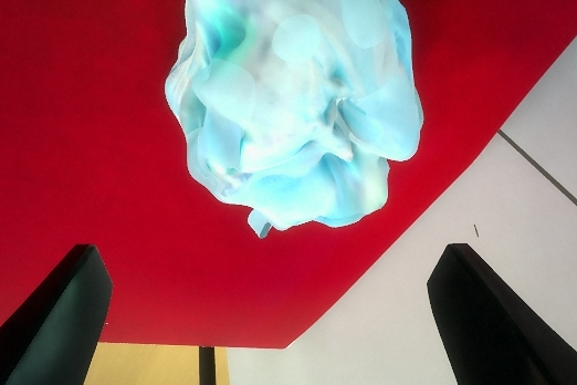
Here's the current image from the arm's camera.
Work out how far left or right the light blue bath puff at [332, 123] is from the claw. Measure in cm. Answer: 2.9cm right
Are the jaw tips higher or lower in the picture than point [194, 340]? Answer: higher
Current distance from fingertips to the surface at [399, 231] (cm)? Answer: 34.2cm
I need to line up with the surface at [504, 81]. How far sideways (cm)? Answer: 19.2cm right
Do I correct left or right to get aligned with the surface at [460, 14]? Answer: right
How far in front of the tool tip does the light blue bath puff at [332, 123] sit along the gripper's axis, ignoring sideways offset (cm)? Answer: 7.8cm
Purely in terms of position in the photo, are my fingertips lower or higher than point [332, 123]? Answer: lower
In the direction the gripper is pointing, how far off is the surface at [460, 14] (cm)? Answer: 20.3cm
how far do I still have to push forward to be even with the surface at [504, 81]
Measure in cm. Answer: 21.5cm
